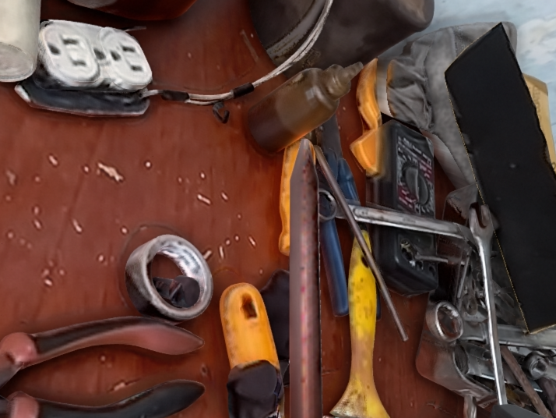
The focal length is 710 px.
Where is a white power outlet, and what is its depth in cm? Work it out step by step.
Location: (75, 83)
Edges: (81, 115), (87, 24)
Apparent span = √((87 − 81)² + (115 − 24)²) = 91 px
Actual span ≈ 4.8 cm
Distance from the camera = focal length × actual span ÷ apparent span = 710 × 4.8 ÷ 91 = 37.5 cm
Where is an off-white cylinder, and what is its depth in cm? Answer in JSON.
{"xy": [15, 33], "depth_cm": 31.6}
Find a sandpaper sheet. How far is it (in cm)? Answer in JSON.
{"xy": [520, 182], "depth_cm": 51.1}
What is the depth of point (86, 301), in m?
0.34
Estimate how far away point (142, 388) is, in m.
0.35
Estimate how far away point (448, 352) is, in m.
0.51
